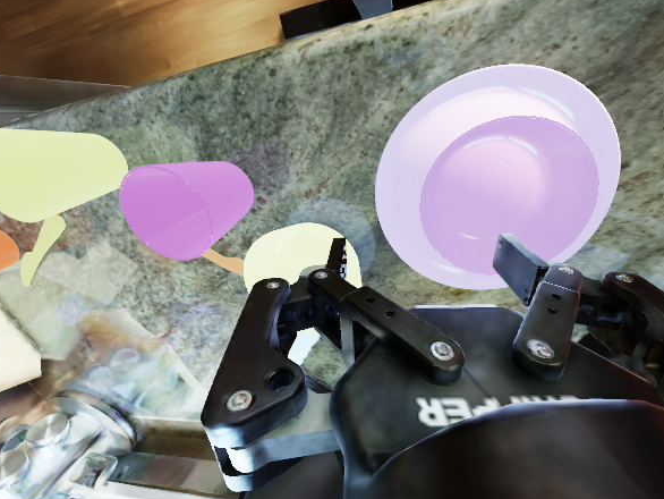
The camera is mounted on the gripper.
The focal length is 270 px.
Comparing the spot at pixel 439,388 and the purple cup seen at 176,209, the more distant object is the purple cup seen at 176,209.
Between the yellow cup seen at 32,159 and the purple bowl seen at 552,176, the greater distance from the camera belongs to the yellow cup.
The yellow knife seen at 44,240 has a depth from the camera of 40.5 centimeters.
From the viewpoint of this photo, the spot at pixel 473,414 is 5.9 centimeters away.
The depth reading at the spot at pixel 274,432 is 6.9 centimeters.
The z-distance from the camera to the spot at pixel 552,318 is 7.3 centimeters.
